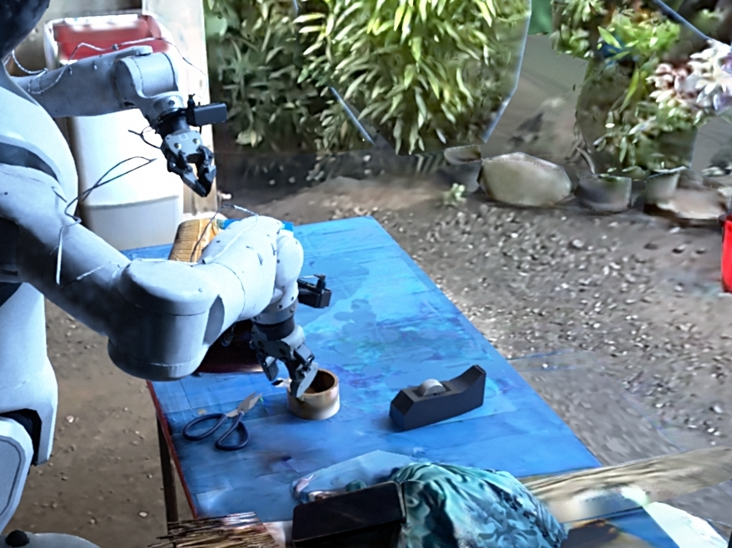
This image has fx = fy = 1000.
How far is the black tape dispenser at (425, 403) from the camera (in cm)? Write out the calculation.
Actual size ≈ 16.5 cm
Endpoints: (388, 415), (485, 384)
Size in the image = √((485 - 388)² + (415 - 384)²) = 102 px
Distance from the camera = focal length × actual size / size in the image = 1000 × 16.5 / 102 = 161.8 cm
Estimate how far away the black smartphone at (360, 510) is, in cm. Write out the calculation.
Actual size ≈ 15.3 cm
Endpoints: (292, 525), (403, 501)
Size in the image = √((403 - 292)² + (525 - 501)²) = 114 px
Distance from the camera = focal length × actual size / size in the image = 1000 × 15.3 / 114 = 134.2 cm
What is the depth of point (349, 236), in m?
2.226
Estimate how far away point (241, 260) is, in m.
1.209
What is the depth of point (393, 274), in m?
2.064
